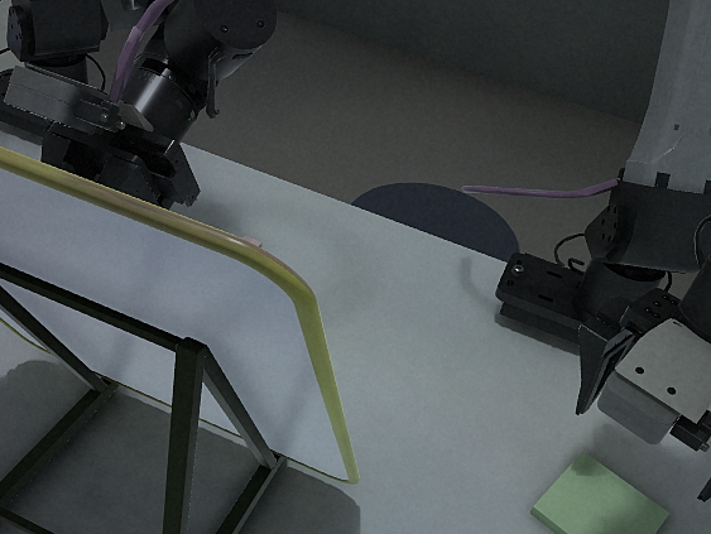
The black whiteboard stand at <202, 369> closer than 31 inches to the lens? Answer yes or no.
Yes.

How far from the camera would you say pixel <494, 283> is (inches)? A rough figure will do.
30

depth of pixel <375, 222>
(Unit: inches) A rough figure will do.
32

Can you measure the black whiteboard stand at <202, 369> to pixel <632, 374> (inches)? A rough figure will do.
10

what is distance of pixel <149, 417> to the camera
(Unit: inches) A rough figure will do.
23

